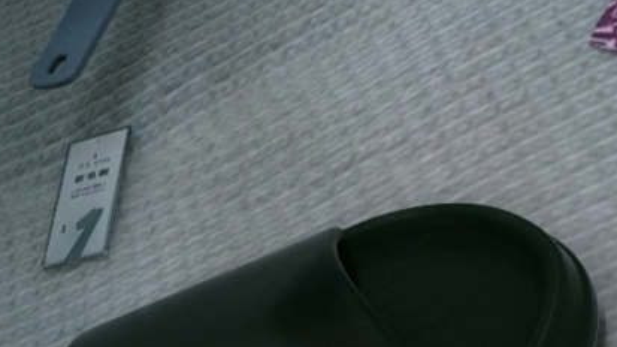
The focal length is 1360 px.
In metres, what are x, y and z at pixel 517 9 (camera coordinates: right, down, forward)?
(0.080, -0.063, 0.517)

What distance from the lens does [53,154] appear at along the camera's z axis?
612 mm

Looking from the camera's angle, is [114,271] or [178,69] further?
[178,69]

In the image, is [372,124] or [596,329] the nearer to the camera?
[596,329]

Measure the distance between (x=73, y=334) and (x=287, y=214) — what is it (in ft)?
0.322

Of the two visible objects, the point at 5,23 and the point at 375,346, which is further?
the point at 5,23

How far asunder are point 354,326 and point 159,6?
29.3 centimetres

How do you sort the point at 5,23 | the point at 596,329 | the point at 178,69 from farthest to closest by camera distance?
the point at 5,23 > the point at 178,69 > the point at 596,329

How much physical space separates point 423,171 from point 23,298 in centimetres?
18.1

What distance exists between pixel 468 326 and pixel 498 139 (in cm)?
9.0

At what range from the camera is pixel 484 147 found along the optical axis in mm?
485

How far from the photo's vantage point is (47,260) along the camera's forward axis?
56.8 cm

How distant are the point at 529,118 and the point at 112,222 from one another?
18.1 cm

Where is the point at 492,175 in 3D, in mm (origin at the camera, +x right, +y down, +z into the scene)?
(65, 1, 476)

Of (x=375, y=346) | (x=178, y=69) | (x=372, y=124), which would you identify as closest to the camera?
(x=375, y=346)

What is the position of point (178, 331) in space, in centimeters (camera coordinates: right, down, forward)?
(-3.8, 4.7, 40.7)

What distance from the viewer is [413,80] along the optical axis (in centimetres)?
52.4

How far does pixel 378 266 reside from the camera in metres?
0.452

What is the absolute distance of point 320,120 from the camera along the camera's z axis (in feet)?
1.763

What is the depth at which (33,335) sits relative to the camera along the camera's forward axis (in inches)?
21.63

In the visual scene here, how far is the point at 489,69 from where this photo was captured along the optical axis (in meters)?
0.506

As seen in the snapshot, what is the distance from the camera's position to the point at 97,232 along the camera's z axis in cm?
56.2

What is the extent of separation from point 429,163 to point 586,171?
0.207ft
